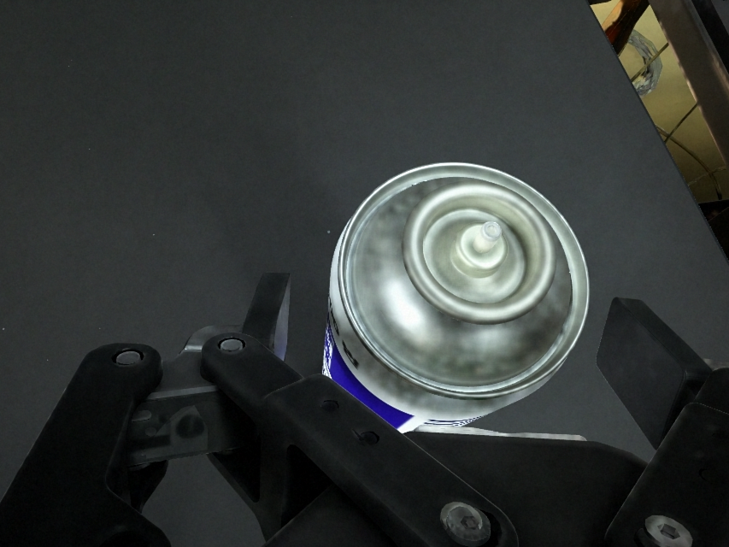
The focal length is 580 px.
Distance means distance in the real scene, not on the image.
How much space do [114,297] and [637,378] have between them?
0.812 ft

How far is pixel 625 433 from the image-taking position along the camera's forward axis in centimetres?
29.2

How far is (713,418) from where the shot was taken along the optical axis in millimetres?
95

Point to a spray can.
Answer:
(492, 256)

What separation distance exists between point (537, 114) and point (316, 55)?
0.141m

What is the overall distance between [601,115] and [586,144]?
2.4cm

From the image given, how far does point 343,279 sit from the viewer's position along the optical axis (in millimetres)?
129

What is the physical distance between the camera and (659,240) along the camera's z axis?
33.2cm

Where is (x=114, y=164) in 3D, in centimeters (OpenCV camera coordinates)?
(-14.2, -6.2, 32.1)

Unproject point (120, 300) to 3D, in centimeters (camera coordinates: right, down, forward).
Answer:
(-12.7, 1.4, 29.3)

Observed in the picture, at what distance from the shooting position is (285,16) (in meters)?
0.369

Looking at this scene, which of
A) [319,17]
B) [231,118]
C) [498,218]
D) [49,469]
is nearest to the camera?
[49,469]

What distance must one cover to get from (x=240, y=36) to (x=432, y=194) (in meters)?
0.287

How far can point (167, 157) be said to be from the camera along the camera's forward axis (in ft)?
1.067

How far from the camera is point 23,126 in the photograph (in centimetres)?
32.5

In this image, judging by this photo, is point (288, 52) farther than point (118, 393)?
Yes

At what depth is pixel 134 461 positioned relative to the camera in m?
0.107

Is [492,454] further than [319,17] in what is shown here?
No
